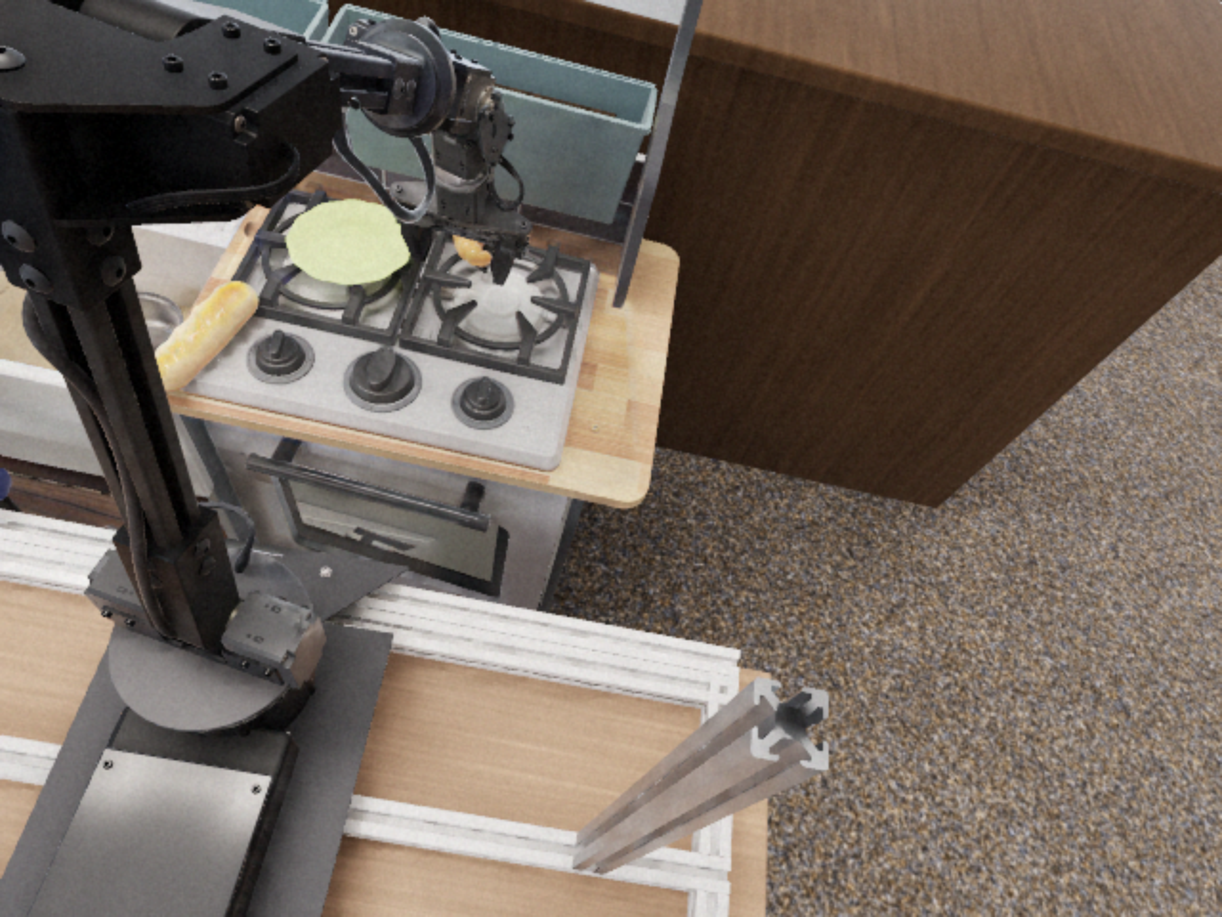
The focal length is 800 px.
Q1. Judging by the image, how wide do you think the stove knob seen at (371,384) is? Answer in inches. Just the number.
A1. 1.8

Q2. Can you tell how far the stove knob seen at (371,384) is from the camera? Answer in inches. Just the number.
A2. 23.4

